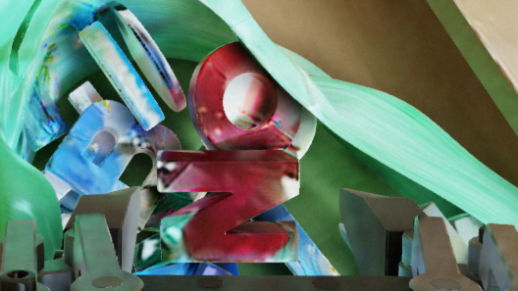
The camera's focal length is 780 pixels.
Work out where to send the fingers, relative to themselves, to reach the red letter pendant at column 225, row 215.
0.3cm left, 1.7cm down, 3.6cm forward.

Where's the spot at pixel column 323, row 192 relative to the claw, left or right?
Right.

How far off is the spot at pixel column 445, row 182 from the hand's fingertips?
~8.3cm.

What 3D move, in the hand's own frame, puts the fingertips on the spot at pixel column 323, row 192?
3.6cm right, 2.0cm down, 7.4cm forward.

